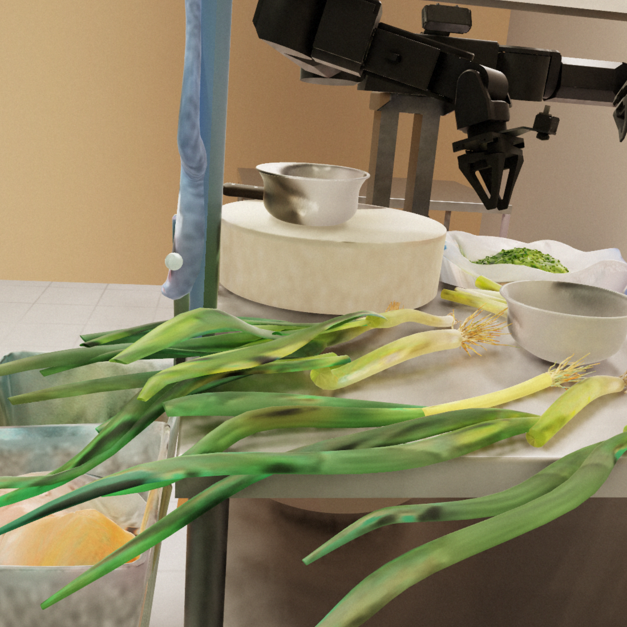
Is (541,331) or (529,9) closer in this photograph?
(541,331)

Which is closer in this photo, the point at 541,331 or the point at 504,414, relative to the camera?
the point at 504,414

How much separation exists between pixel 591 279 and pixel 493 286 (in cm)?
15.2

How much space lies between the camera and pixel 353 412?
2.190 ft

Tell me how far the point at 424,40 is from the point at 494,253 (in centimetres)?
45.5

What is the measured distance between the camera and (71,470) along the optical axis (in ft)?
2.046

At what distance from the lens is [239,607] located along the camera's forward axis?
912 mm

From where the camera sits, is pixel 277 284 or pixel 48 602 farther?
pixel 277 284

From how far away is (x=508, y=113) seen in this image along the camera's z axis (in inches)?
40.30

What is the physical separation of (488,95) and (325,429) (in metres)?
0.578

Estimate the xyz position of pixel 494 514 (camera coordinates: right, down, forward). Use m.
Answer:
(0.146, 0.161, 0.582)

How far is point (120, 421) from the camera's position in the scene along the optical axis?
64.5cm

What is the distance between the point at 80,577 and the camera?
552 mm

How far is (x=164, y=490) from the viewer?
1.316m

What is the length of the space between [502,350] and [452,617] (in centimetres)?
34.4

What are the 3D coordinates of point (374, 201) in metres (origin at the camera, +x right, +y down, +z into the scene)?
(0.138, -0.254, 1.620)

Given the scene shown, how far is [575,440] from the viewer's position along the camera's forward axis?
69.2 cm

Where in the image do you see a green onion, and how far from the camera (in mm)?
(348,455), 593 mm
